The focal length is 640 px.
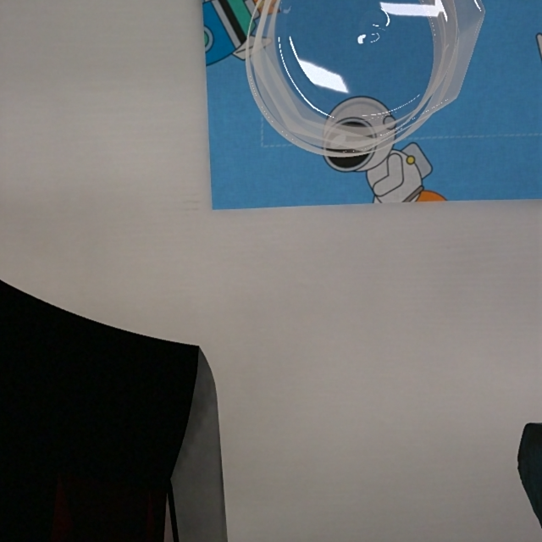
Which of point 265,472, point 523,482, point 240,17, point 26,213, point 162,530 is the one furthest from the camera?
point 265,472

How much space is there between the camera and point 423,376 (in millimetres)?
309

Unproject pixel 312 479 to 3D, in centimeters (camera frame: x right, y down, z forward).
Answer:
(2.1, 10.5, 32.1)

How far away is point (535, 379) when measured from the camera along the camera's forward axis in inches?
12.15

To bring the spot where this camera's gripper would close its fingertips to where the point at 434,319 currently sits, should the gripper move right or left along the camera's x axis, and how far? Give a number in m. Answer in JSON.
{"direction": "right", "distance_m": 0.069}

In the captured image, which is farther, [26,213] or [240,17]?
[26,213]

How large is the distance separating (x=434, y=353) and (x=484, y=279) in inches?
1.66

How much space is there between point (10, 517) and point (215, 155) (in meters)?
0.27

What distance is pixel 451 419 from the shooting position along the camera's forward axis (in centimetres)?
31.3

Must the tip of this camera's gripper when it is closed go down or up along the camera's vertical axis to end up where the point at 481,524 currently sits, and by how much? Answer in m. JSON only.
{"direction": "down", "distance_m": 0.101}

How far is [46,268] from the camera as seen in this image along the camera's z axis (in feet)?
0.98

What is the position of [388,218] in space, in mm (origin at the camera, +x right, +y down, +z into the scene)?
(54, -24, 293)

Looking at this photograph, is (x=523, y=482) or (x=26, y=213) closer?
(x=523, y=482)

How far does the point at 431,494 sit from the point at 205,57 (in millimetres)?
237

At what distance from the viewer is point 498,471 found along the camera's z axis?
0.32 m

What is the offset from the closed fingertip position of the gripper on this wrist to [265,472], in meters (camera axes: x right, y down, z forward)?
(-0.011, 0.073, 0.191)

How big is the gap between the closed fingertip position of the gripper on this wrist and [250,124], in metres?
0.18

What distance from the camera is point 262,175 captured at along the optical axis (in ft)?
0.95

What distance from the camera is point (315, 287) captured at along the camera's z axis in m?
0.30

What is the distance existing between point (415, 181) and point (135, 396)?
0.921 ft

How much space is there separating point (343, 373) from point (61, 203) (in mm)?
155

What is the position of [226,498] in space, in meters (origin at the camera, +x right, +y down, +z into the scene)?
(-0.023, 0.115, 0.324)

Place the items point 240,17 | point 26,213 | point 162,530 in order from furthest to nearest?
point 26,213 → point 240,17 → point 162,530

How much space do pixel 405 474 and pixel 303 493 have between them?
0.05m

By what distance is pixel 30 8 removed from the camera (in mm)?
275

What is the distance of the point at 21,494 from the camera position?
2.1 centimetres

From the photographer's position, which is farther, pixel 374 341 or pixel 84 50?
pixel 374 341
